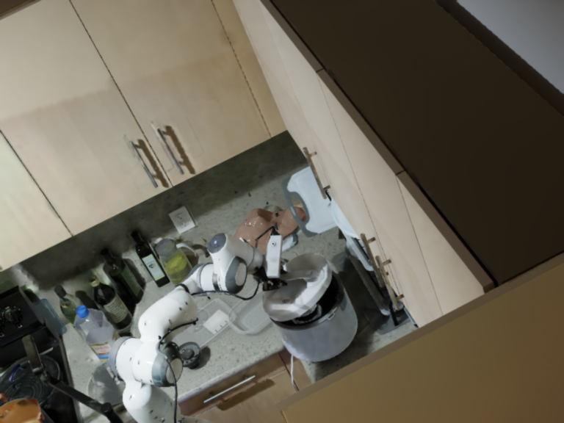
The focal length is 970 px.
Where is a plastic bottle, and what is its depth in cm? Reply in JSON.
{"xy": [98, 336], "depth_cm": 340.9}
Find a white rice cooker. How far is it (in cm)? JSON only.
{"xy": [302, 297], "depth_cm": 302.1}
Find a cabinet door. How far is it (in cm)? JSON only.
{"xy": [377, 173], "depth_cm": 189.0}
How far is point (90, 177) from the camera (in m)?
3.047
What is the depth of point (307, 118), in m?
2.523
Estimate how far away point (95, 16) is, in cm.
273.5
